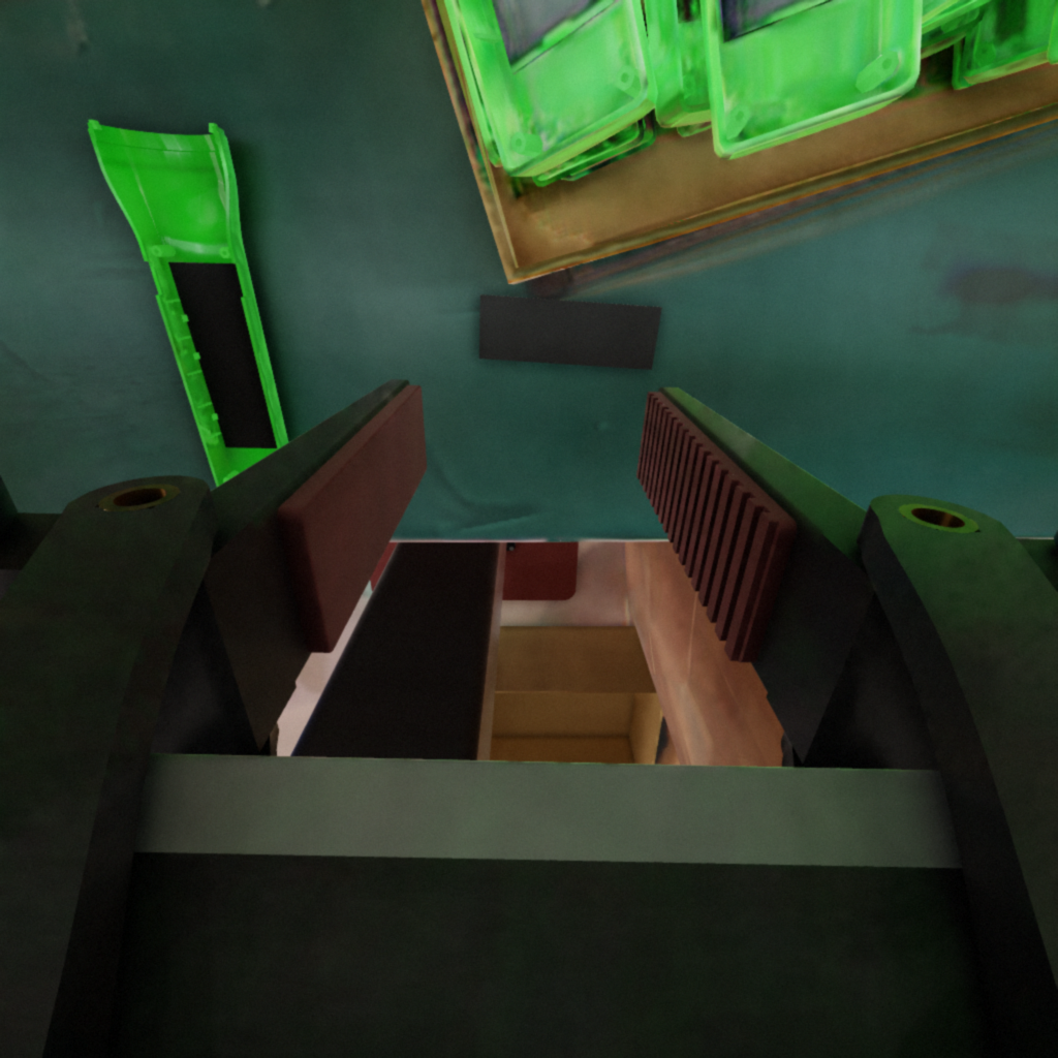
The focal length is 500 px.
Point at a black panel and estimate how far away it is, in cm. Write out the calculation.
Location: (572, 341)
Endpoints: (479, 326), (657, 338)
Apparent span = √((657 - 479)² + (338 - 326)²) = 178 px
Real span ≈ 9.3 cm
Depth = focal length · real span / apparent span = 500 · 9.3 / 178 = 26.1 cm
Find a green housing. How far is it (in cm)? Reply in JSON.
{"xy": [174, 187], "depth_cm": 23.1}
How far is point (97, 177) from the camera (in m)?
0.23
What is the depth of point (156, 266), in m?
0.23
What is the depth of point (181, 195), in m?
0.23
